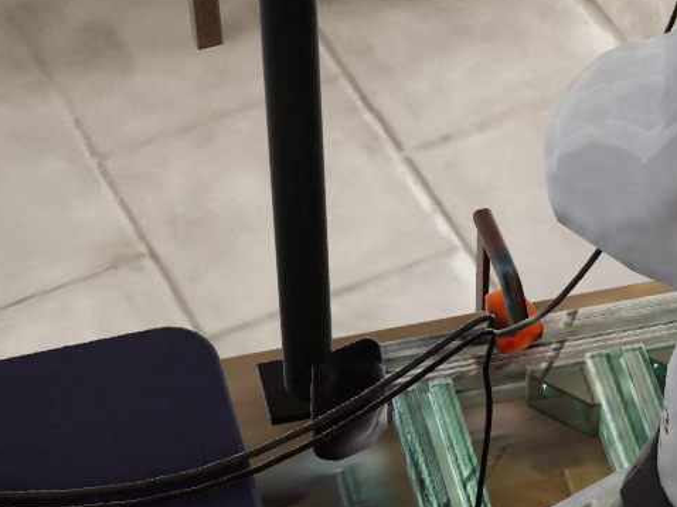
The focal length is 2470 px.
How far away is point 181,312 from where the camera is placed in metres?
2.639

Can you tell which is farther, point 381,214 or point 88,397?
point 381,214

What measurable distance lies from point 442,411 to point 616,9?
1502 mm

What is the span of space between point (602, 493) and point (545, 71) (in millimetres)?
1580

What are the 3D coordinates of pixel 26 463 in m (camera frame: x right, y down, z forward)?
(-0.168, 0.113, 1.321)

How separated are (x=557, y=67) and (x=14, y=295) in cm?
69.4

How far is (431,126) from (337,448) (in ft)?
4.340

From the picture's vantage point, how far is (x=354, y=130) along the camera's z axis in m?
2.816

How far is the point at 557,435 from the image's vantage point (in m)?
1.550

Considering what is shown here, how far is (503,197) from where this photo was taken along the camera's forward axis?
8.992 feet

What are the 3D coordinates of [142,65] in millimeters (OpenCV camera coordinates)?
(-230, -220, 2897)

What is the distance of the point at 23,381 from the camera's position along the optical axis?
1.359 meters

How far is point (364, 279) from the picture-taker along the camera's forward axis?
8.740 feet

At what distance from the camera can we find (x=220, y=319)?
263.1 cm

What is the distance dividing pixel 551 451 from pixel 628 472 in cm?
22.3

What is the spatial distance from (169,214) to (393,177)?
254 mm

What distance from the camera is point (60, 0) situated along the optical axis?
9.767 ft

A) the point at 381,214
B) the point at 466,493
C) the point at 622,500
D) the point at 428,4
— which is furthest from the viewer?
the point at 428,4

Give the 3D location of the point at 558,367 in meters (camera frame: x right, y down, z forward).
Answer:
(0.138, 0.071, 1.540)

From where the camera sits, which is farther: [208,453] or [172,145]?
[172,145]

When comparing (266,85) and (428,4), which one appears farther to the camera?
(428,4)

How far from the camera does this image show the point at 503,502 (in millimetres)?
1517

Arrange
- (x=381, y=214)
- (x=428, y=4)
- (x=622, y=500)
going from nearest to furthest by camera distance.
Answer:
(x=622, y=500) < (x=381, y=214) < (x=428, y=4)
